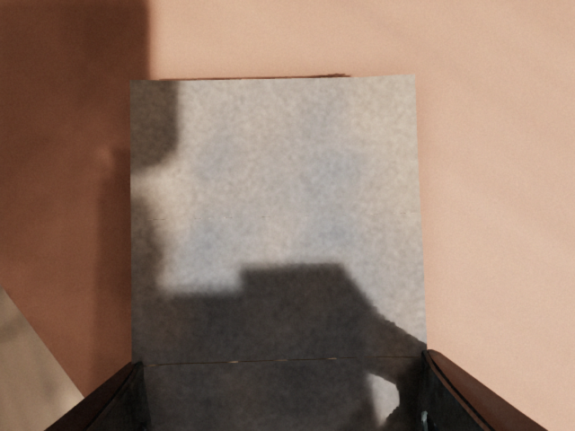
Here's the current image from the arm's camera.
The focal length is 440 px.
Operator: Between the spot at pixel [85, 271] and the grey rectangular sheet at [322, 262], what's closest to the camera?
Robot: the grey rectangular sheet at [322, 262]
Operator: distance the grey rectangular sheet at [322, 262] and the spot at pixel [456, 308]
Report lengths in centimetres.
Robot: about 5.6 cm
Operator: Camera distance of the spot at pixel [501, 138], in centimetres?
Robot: about 12.2 cm
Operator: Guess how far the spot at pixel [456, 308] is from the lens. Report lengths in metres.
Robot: about 0.127 m
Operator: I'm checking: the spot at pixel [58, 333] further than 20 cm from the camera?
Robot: nope
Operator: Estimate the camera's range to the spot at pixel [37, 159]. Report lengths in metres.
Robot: about 0.119 m
